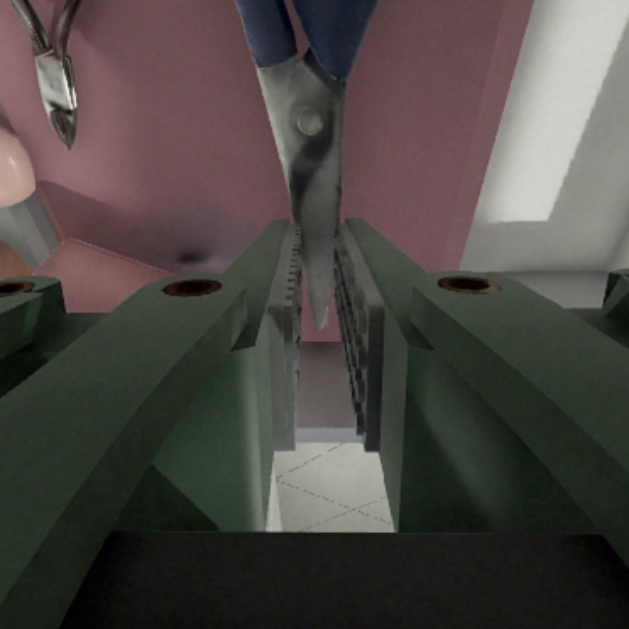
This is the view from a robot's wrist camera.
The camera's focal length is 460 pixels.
[INFO] hand lateral shift for the silver metal nippers (meters): 0.070 to the left
[INFO] the silver metal nippers distance along gripper axis (meters): 0.016
